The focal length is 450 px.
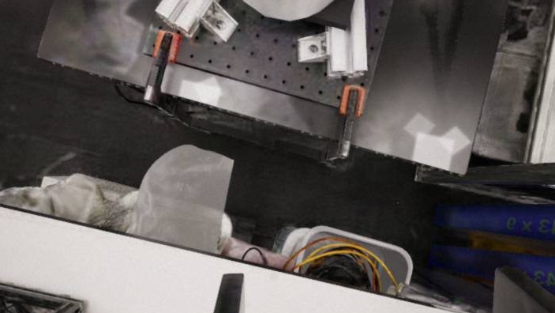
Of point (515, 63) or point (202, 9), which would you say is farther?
point (515, 63)

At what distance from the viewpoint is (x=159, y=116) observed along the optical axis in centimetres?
168.4

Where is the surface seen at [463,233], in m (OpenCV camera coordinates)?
(0.701, 0.289, 1.680)

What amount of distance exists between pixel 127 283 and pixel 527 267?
0.933 metres

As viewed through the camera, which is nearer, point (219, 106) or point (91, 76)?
point (219, 106)

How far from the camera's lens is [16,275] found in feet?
2.589

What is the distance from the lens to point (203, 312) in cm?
79.1

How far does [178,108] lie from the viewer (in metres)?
0.701

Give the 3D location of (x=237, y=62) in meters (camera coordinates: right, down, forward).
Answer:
(-0.053, -0.126, 0.593)

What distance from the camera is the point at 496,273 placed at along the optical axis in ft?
0.500

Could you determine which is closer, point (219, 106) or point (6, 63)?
point (219, 106)

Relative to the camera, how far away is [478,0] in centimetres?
61.6

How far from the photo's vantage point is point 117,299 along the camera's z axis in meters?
0.790

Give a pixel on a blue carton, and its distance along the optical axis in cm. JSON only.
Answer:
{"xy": [524, 220], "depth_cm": 113.5}

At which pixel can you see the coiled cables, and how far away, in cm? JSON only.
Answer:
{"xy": [324, 269], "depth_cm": 106.7}

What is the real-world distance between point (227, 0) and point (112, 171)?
1.236 metres

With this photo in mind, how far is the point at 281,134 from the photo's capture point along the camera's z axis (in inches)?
62.40

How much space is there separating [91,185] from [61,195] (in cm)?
6.9

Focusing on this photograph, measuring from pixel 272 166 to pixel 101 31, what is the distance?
1.119 metres
